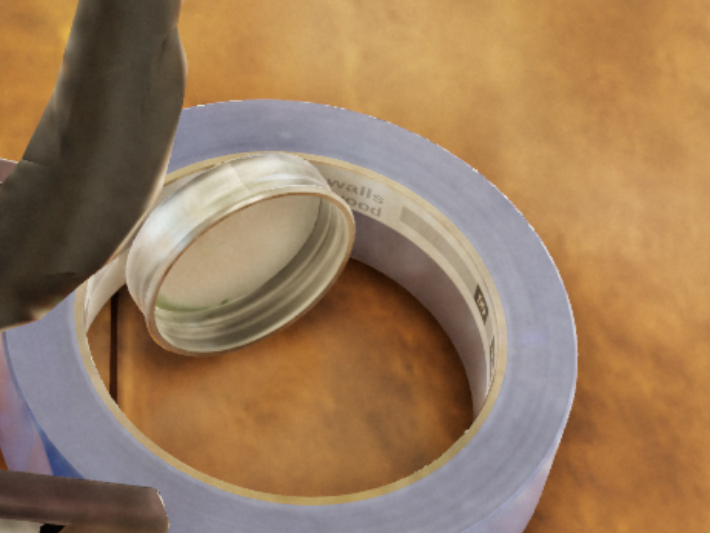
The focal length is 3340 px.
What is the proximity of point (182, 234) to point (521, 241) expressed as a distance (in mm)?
68

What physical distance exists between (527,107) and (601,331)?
2.29 inches

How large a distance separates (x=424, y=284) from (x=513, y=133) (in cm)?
5.3

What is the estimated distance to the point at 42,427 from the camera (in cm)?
60.2

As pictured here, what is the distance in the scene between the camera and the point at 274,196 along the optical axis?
0.620 m

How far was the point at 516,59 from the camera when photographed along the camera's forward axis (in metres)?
0.708

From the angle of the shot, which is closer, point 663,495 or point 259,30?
point 663,495

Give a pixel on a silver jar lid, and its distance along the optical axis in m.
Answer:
(208, 298), 0.651 m

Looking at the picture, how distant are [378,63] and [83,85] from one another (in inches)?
16.38

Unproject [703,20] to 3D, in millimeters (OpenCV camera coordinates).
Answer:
(75, -53, 723)

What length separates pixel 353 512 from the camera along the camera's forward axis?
600mm

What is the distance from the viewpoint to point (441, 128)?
694mm

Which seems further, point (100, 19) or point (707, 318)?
point (707, 318)

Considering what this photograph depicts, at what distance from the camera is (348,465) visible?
0.640 m

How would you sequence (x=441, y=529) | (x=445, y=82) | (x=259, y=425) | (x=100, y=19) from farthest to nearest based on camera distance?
(x=445, y=82) > (x=259, y=425) > (x=441, y=529) > (x=100, y=19)

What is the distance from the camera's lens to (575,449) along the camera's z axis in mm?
650

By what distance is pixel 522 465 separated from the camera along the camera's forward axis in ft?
2.008

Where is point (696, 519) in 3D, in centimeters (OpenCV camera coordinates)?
(6.6, 4.9, 64.5)
